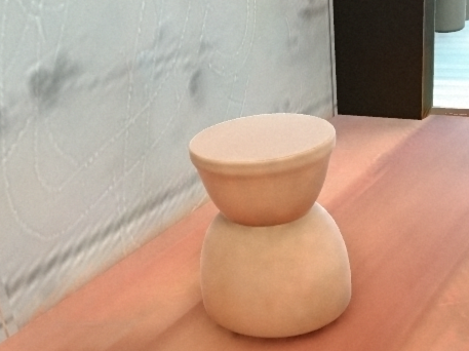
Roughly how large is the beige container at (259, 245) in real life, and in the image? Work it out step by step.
True span ≈ 6.6 cm
Edges: (257, 115), (282, 337)
Span in the image = √((282 − 257)² + (337 − 115)²) = 223 px
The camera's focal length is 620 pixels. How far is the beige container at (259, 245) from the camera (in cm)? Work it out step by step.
Distance = focal length × true span ÷ span in the image = 620 × 6.6 ÷ 223 = 18.3 cm
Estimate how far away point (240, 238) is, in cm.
17.5
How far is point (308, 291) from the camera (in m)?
0.172
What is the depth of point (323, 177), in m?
0.170
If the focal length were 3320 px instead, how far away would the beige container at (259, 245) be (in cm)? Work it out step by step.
Distance = focal length × true span ÷ span in the image = 3320 × 6.6 ÷ 223 = 98.3 cm
